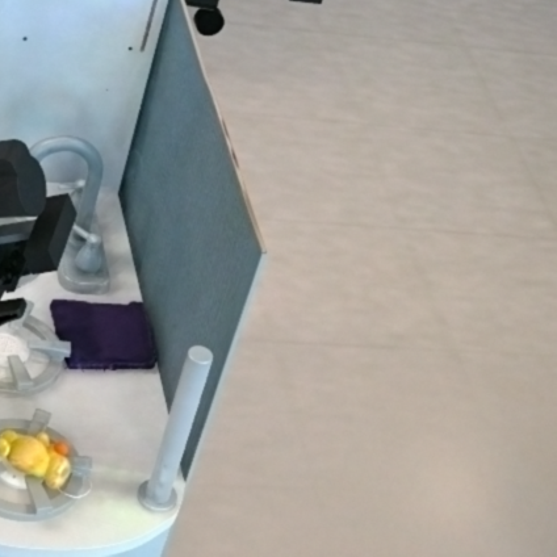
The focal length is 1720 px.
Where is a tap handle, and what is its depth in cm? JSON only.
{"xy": [91, 260], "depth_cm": 198.0}
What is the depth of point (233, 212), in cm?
169.7
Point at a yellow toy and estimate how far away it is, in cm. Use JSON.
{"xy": [26, 448], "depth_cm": 171.8}
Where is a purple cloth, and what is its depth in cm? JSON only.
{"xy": [88, 326], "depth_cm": 193.3}
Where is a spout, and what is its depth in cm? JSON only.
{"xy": [88, 204], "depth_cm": 198.9}
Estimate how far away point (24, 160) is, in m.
1.578
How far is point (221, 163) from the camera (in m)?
1.746
